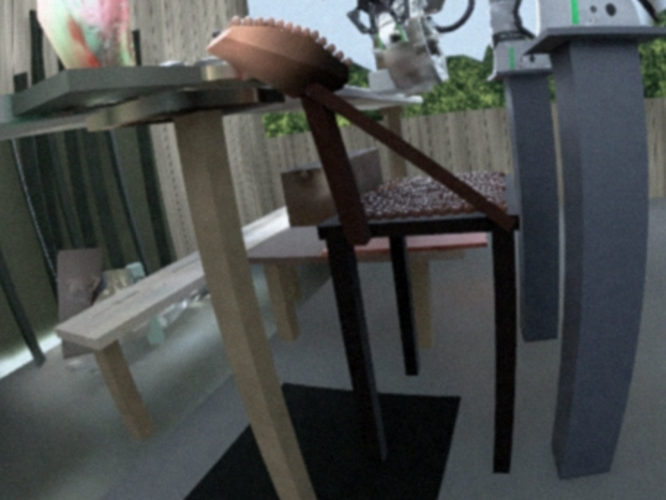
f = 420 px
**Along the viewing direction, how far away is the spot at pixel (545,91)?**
1175 mm

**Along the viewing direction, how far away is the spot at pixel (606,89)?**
560 mm

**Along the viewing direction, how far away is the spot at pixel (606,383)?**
720 mm

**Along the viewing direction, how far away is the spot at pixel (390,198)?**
973 mm

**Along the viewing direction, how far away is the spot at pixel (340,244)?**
869 mm

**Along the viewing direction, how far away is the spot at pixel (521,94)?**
1200 mm

